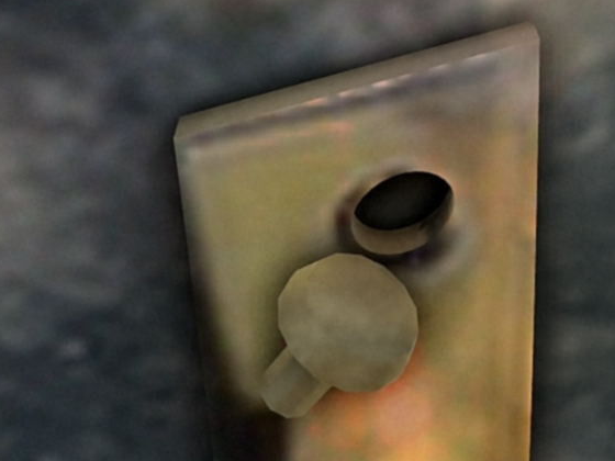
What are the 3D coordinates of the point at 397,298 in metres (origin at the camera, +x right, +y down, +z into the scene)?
(0.006, 0.005, 0.086)

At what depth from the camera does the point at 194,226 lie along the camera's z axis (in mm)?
90

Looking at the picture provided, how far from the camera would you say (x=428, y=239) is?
0.294 ft

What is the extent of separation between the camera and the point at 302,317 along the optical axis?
0.08 metres

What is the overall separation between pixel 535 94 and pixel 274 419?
0.04 meters

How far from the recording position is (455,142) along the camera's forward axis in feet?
0.28

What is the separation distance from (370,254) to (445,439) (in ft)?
0.06

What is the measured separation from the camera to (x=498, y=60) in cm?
8.2

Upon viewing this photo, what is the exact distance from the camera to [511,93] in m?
0.08

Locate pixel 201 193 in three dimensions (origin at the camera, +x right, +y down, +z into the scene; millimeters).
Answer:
(-8, -3, 88)

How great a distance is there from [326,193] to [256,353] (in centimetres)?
1.6

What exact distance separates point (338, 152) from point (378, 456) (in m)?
0.03

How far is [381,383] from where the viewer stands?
84 mm

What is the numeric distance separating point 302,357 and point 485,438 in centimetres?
2.3

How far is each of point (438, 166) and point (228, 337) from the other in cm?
2.2

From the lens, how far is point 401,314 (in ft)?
0.28

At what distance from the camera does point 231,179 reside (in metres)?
0.09

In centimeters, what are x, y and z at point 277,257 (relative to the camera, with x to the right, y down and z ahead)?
(-0.2, 0.2, 9.1)
